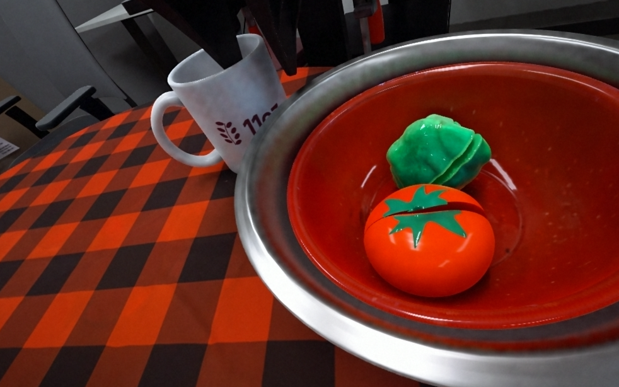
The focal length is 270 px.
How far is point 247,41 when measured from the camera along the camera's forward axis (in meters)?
0.232

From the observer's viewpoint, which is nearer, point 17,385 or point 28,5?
point 17,385

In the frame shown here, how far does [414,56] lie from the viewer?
18.1 centimetres

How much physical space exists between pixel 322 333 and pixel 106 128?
1.737ft

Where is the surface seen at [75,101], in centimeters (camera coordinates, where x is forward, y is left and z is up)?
(87.3, 75.6, 29.7)

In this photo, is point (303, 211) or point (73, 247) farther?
point (73, 247)

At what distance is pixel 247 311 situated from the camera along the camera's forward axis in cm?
17.2

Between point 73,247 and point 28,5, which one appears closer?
point 73,247

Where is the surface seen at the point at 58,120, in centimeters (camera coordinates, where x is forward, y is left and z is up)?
(82.0, 76.1, 22.1)

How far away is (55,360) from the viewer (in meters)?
0.191

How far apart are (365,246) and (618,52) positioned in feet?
0.477

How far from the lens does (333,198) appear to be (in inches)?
7.16

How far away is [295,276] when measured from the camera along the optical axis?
3.73 inches

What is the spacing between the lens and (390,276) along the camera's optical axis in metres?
0.123

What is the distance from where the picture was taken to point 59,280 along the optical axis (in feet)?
0.798

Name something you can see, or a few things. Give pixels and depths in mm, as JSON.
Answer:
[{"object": "green broccoli", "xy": [408, 162], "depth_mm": 157}]

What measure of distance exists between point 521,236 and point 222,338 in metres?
0.184

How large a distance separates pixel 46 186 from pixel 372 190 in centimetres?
44.7
